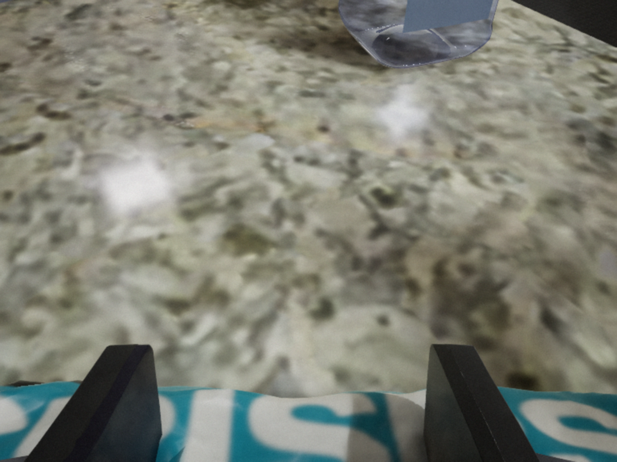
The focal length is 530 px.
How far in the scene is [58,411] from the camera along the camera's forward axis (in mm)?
103

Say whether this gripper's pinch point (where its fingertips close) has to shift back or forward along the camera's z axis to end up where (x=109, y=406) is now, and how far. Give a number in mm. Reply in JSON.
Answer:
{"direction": "back", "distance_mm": 23}

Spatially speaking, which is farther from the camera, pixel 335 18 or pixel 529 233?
pixel 335 18

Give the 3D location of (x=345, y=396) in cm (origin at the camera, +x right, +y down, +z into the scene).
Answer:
(0.7, 3.3, 10.5)

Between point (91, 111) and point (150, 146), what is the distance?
0.04m

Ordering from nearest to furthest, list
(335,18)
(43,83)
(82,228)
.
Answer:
1. (82,228)
2. (43,83)
3. (335,18)

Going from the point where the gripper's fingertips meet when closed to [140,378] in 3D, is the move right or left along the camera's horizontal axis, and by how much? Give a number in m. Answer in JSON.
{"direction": "left", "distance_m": 0.024}

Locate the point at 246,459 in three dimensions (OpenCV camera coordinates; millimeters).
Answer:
(-11, 41, 95)

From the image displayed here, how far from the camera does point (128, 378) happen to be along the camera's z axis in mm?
80

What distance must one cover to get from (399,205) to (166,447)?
12.0 cm

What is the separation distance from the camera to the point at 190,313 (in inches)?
6.08

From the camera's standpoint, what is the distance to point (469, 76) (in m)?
0.25

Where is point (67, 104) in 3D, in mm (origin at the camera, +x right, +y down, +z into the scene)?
(-103, -54, 228)

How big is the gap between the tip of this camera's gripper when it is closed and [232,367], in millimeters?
50

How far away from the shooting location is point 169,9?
0.967 feet

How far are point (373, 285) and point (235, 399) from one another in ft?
0.23

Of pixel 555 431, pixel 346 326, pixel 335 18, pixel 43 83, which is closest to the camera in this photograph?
pixel 555 431

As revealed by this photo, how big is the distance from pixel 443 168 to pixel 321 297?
0.08 meters

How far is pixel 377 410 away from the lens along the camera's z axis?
10.2 cm

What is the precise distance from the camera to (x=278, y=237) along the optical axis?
0.18 meters

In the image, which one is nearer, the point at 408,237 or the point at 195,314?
the point at 195,314

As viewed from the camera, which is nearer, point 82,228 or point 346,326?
point 346,326

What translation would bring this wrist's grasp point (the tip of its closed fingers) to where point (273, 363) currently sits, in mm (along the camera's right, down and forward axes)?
(-6, 8, 47)

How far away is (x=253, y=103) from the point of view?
231mm

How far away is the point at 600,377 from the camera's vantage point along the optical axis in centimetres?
14.3

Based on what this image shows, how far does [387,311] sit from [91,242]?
0.10 metres

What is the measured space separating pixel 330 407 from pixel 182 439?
28 millimetres
